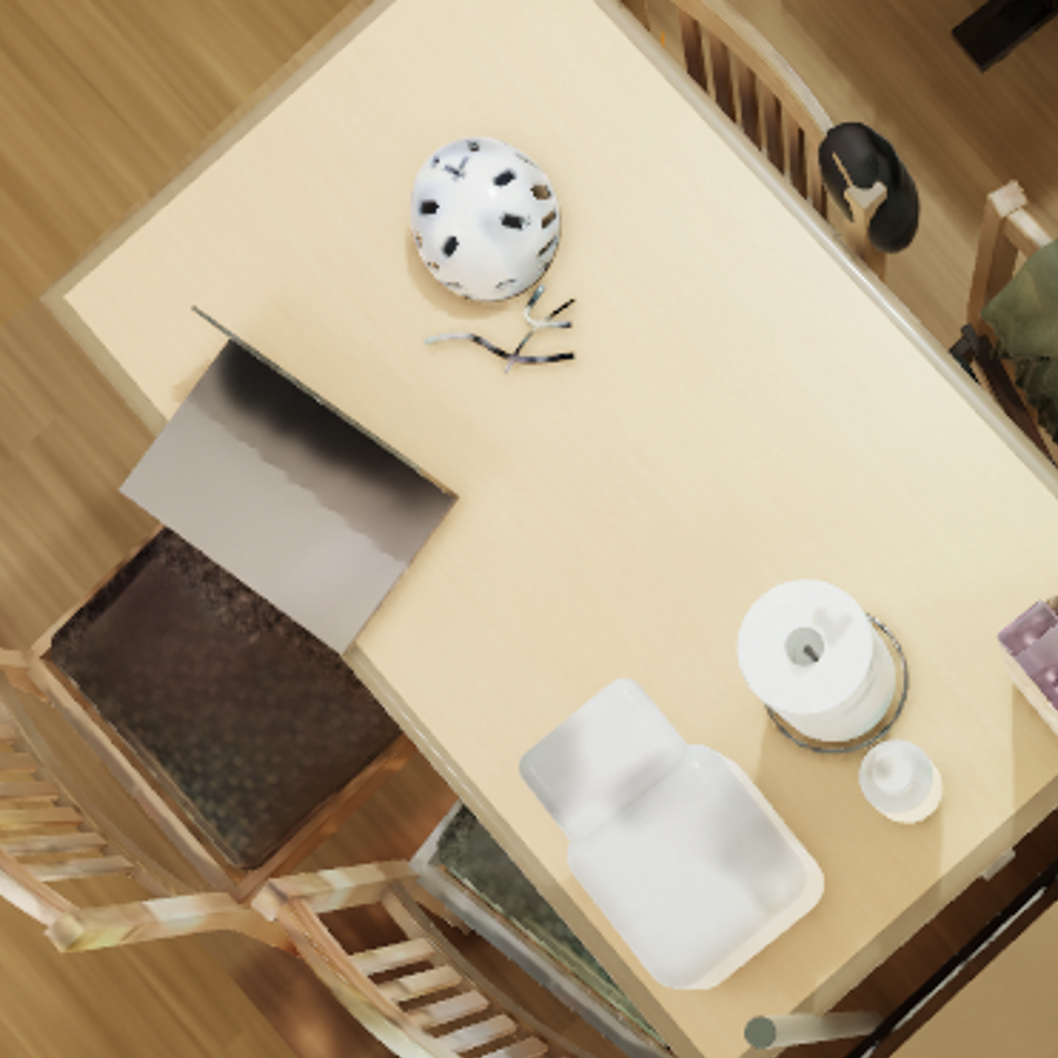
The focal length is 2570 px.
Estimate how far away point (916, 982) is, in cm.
361.2
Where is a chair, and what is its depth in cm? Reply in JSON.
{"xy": [172, 637], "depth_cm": 335.2}
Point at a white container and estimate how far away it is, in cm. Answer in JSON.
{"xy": [640, 822], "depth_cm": 268.5}
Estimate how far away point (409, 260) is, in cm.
305.3
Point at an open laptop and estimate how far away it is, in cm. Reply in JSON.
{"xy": [295, 494], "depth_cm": 301.5}
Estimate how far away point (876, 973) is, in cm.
362.1
